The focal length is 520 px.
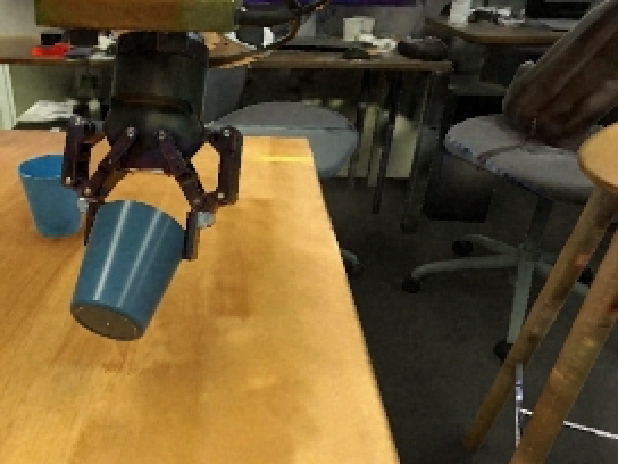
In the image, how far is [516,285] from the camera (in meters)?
1.833

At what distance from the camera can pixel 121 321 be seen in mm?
344

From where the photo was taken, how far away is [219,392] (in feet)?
1.344

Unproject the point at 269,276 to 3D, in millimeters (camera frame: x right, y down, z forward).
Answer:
(-50, 47, 563)

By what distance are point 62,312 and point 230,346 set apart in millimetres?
165

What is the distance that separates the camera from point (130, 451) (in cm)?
34.9

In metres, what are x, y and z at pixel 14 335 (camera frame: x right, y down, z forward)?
(-0.266, 0.094, 0.426)

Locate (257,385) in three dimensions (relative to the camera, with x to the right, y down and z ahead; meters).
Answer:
(-0.046, 0.122, 0.423)

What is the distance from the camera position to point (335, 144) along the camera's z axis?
163.2 centimetres

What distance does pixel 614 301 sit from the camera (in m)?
0.830

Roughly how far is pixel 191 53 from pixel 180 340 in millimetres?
244

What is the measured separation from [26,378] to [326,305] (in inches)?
11.10

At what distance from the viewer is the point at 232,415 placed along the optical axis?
39.3cm

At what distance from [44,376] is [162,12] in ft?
0.968

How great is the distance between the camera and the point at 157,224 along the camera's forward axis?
368 mm

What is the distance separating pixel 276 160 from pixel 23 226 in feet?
1.372

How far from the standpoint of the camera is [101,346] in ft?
1.416

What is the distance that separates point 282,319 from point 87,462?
8.63 inches
